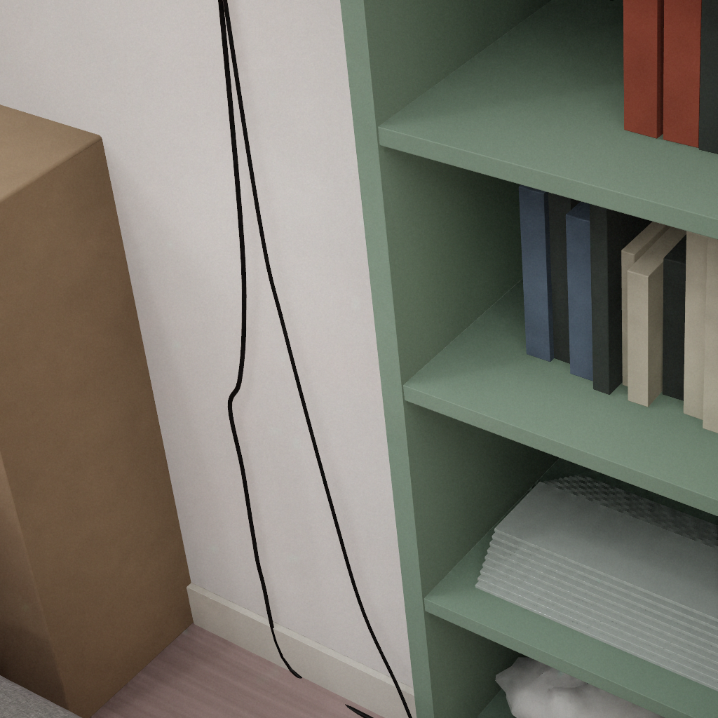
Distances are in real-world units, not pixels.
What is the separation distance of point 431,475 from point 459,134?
1.632 feet

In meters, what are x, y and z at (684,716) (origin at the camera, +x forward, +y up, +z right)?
(2.004, -0.405, 0.369)

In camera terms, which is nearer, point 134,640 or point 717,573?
point 717,573

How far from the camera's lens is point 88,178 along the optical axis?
7.554 ft

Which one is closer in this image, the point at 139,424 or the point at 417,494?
the point at 417,494

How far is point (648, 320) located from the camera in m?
1.859

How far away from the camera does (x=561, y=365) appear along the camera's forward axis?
6.573ft

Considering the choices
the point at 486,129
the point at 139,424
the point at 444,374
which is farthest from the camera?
the point at 139,424

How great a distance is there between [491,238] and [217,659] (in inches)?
38.07

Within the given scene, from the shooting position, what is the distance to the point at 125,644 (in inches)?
104.86

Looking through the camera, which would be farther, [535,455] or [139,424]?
[139,424]

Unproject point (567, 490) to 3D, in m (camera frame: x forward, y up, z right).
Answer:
(2.249, -0.167, 0.265)

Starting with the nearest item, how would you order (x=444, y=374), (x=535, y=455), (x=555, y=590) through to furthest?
1. (x=444, y=374)
2. (x=555, y=590)
3. (x=535, y=455)

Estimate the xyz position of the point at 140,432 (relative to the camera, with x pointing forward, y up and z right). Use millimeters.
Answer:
(2544, -106, -314)

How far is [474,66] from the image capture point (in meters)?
1.899

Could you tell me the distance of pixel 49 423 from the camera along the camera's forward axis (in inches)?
93.71

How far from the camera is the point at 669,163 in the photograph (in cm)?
169.6

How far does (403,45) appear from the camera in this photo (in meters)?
1.806

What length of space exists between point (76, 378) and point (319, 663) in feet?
1.909

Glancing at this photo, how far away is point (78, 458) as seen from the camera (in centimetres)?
245.1

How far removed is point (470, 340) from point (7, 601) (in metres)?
0.875

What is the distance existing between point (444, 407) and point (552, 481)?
1.154ft

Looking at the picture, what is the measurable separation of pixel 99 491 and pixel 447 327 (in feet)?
2.286
